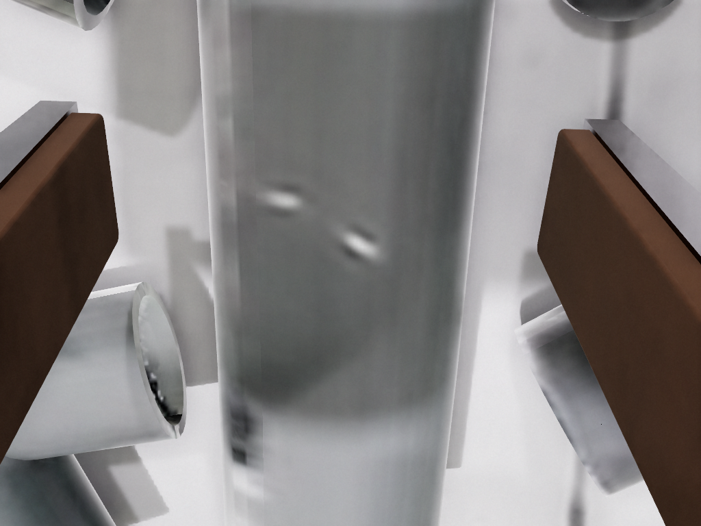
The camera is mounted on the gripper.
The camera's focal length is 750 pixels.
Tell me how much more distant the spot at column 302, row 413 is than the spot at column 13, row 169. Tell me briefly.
26 millimeters behind.
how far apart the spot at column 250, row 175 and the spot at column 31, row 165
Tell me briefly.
Best guess: 22 millimeters.
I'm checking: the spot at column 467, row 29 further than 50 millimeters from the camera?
yes
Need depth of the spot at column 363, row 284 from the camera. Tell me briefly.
Around 81 millimeters.
